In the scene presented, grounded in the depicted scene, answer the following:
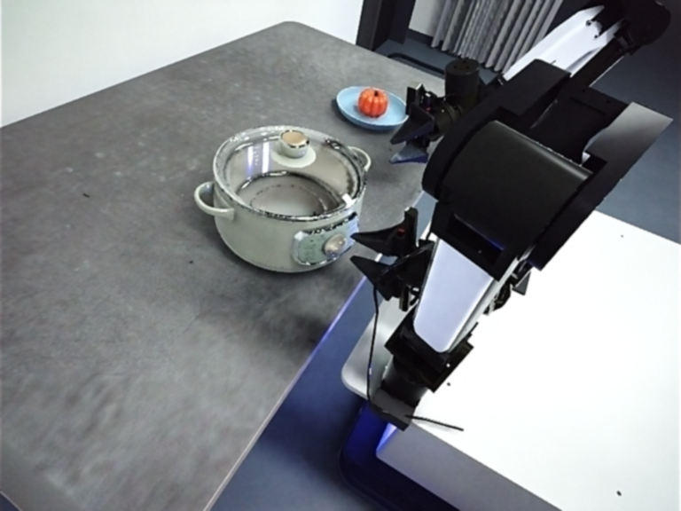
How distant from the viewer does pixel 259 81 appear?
104.5 centimetres

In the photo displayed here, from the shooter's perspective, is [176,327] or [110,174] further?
[110,174]

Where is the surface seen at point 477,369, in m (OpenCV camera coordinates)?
(0.204, 0.170, 0.565)

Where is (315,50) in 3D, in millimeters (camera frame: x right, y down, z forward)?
(-83, -673, 1243)

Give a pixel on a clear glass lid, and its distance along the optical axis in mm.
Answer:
[263, 163], 556 mm

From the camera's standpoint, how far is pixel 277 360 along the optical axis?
20.92 inches

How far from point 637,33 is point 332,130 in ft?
1.987

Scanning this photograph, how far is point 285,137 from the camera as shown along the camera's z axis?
55.2 cm

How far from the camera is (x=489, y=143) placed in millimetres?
204

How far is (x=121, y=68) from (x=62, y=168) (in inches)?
14.06

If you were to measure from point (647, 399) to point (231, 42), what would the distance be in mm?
1334

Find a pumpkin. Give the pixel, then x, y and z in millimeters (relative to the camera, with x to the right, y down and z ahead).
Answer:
[376, 107], at (92, -379, 973)

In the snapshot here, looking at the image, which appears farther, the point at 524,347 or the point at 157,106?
the point at 157,106

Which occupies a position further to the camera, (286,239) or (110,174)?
(110,174)

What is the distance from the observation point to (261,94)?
1000 millimetres

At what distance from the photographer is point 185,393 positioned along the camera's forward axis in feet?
1.584

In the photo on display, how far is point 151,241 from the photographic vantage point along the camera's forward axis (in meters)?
0.629

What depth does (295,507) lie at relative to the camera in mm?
1054

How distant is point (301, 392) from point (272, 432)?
0.502ft

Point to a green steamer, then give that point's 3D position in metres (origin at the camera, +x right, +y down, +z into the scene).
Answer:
(314, 243), at (-0.038, -0.018, 0.554)
